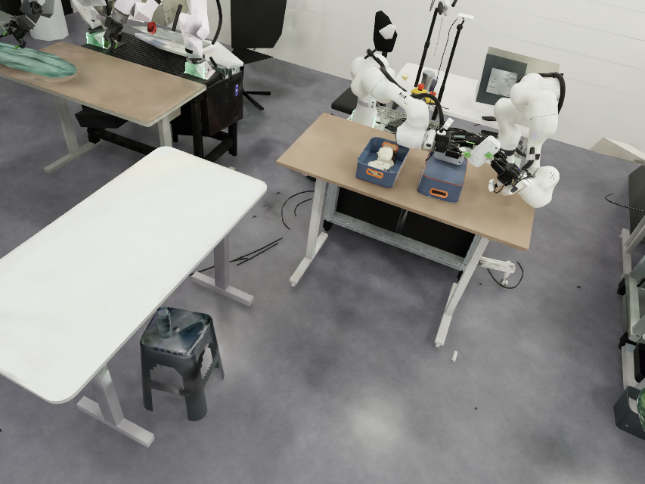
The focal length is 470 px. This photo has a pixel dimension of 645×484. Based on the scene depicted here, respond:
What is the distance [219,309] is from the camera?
8.869ft

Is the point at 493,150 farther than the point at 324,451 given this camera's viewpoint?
No

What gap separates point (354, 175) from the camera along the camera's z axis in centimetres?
228.6

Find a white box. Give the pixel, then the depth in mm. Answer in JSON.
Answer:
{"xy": [475, 159], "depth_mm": 2112}

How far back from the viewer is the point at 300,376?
8.078 ft

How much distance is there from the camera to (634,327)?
2.78 meters

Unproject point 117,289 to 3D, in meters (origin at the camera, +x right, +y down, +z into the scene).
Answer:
(-0.720, 0.166, 1.630)

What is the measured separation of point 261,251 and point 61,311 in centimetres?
163.2

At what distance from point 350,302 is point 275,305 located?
45.6 centimetres

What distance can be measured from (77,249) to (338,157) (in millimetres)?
1271

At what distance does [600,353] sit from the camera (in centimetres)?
285.1

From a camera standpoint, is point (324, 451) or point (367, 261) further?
point (367, 261)

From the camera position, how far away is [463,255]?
3.04 metres

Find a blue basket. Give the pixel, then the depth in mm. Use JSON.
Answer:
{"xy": [448, 175], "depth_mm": 2212}

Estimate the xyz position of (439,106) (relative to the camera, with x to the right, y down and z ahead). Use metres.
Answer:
(0.513, -0.595, 2.102)

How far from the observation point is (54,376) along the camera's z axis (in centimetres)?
136.8

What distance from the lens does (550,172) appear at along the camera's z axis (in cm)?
208.2

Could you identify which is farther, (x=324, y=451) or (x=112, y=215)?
(x=324, y=451)

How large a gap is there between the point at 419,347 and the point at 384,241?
764 mm
